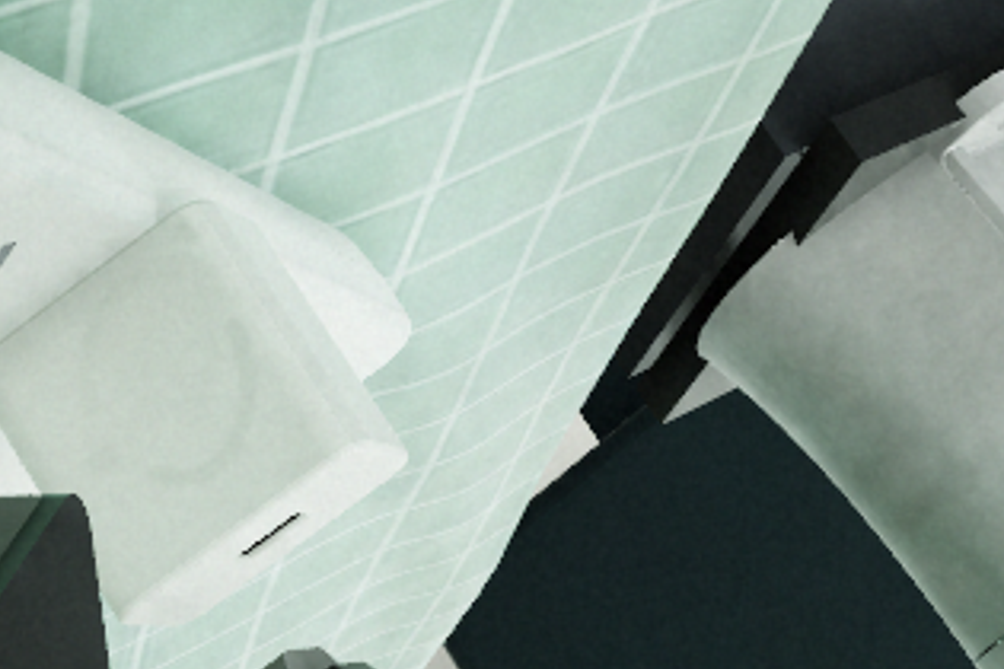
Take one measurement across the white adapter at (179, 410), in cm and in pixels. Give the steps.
Real span: about 5.6 cm
Edges: (88, 274), (277, 557)
Span in pixels = sqrt((277 - 88)^2 + (557 - 274)^2) = 340 px
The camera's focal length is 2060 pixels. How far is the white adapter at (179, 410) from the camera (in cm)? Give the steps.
Distance = focal length * real span / span in pixels = 2060 * 5.6 / 340 = 33.9 cm
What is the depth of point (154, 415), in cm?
33.1
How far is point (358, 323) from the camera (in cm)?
43.0
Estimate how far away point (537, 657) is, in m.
1.391
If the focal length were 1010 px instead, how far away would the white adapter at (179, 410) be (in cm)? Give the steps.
Distance = focal length * real span / span in pixels = 1010 * 5.6 / 340 = 16.6 cm
